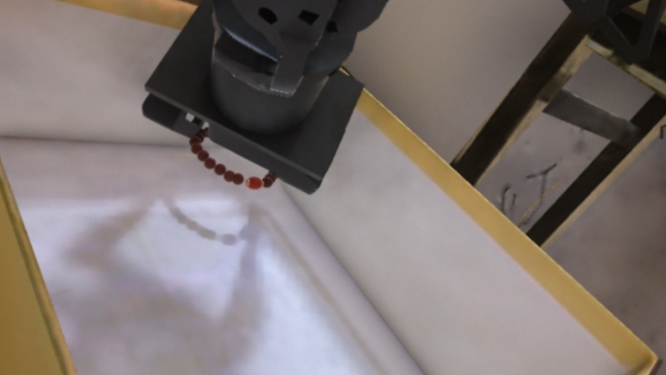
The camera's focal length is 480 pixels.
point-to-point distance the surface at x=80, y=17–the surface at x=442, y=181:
24 cm
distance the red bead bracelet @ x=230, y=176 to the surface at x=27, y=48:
14 cm
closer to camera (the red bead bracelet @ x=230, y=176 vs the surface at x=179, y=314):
The surface at x=179, y=314
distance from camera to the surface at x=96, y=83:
30 cm
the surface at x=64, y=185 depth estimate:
29 cm
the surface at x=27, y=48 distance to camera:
27 cm
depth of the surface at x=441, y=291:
30 cm
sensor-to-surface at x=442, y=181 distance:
31 cm
